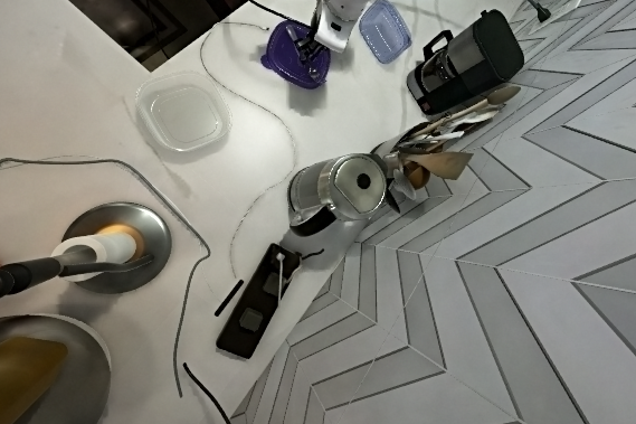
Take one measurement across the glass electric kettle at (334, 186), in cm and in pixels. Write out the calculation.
Actual size ~ 12.4 cm
Edges: (327, 160), (345, 221)
Size in pixels = sqrt((345 - 327)**2 + (221 - 160)**2) = 64 px
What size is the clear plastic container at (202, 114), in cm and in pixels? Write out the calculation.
Actual size ~ 16.9 cm
Edges: (165, 73), (202, 147)
Size in pixels = sqrt((202 - 165)**2 + (147 - 73)**2) = 83 px
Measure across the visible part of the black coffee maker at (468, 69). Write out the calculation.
Actual size ~ 15.6 cm
Edges: (448, 45), (486, 91)
Size in pixels = sqrt((486 - 448)**2 + (91 - 45)**2) = 60 px
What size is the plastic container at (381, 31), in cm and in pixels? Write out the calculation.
Actual size ~ 16.1 cm
Edges: (368, 7), (399, 55)
Size in pixels = sqrt((399 - 368)**2 + (55 - 7)**2) = 57 px
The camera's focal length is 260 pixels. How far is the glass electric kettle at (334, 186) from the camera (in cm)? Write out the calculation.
Depth = focal length * actual size / size in pixels = 260 * 12.4 / 64 = 50.4 cm
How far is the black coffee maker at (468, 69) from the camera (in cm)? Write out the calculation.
Depth = focal length * actual size / size in pixels = 260 * 15.6 / 60 = 67.6 cm
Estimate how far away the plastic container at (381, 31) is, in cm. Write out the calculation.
Depth = focal length * actual size / size in pixels = 260 * 16.1 / 57 = 73.4 cm
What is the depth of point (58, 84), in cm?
50.8
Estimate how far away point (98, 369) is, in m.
0.480
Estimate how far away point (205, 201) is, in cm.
59.0
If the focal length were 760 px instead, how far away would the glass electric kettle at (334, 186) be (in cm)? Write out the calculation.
Depth = focal length * actual size / size in pixels = 760 * 12.4 / 64 = 147.2 cm
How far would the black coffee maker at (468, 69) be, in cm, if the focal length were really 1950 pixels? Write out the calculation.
Depth = focal length * actual size / size in pixels = 1950 * 15.6 / 60 = 507.0 cm
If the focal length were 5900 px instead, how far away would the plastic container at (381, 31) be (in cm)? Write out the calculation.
Depth = focal length * actual size / size in pixels = 5900 * 16.1 / 57 = 1666.5 cm
